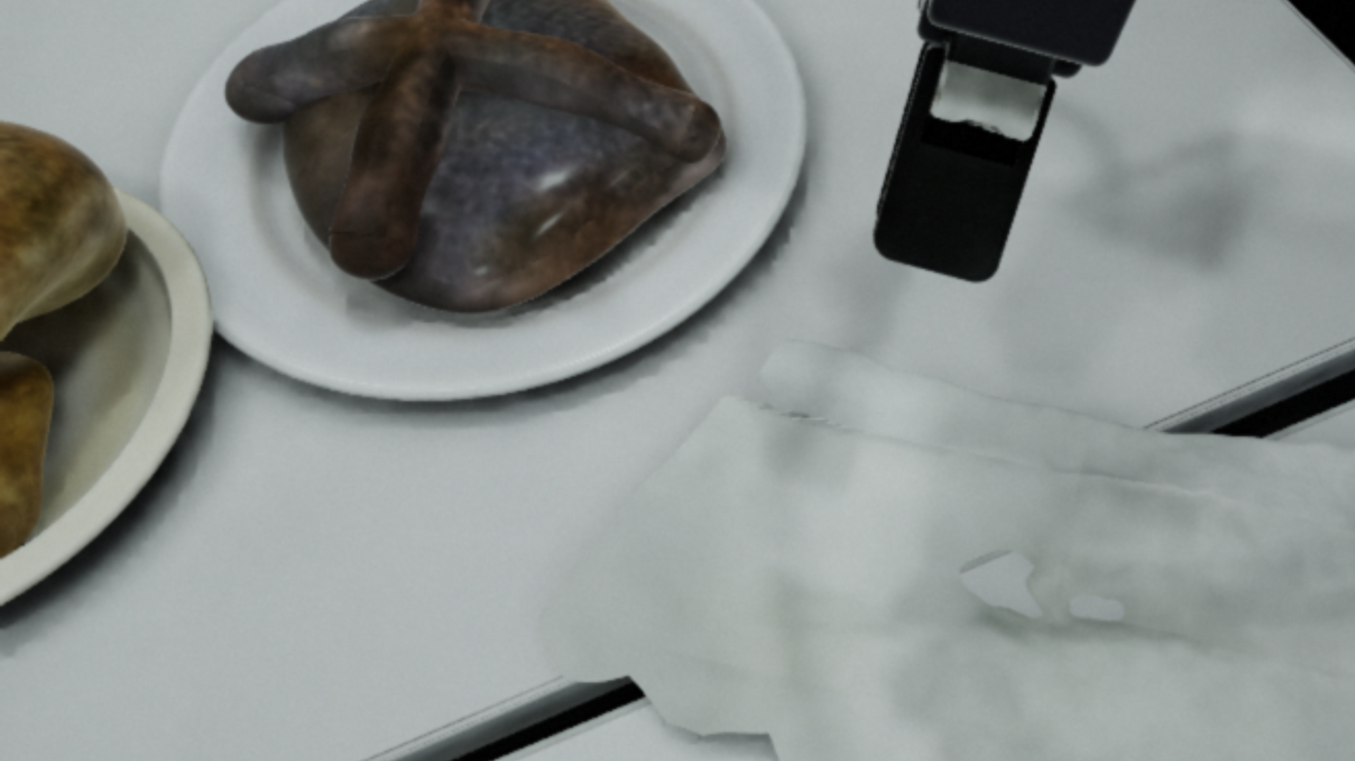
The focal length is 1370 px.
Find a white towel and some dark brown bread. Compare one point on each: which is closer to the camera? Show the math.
White towel: pixel (1279, 588), depth: about 31.6 cm
Dark brown bread: pixel (522, 141), depth: about 37.3 cm
Depths: 31.6 < 37.3
Answer: white towel
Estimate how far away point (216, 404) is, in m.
0.361
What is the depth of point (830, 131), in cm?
41.6
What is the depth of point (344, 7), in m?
0.446
